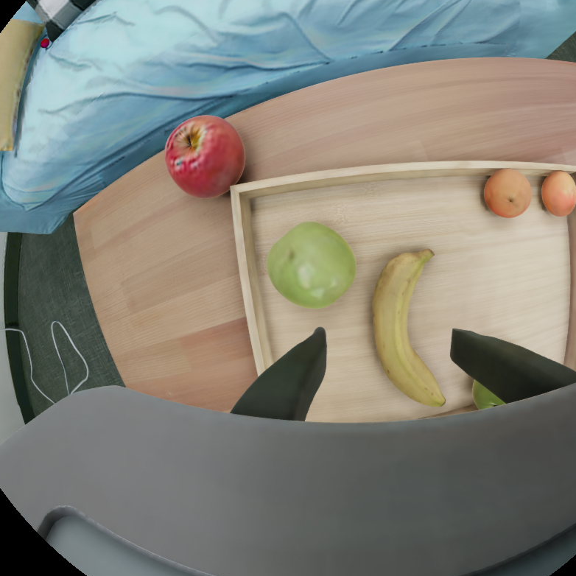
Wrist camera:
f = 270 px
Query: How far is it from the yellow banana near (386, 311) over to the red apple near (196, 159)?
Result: 8.2 inches
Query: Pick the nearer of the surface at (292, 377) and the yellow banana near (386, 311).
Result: the surface at (292, 377)
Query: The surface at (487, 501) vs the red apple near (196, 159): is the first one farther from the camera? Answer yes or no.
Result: no
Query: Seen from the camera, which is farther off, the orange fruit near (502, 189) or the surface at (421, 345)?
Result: the surface at (421, 345)
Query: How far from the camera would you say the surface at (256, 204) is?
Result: 10.3 inches
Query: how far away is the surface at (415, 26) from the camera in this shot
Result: 12.1 inches
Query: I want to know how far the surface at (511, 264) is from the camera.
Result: 8.9 inches
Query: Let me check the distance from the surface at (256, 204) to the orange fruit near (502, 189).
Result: 9.7 inches
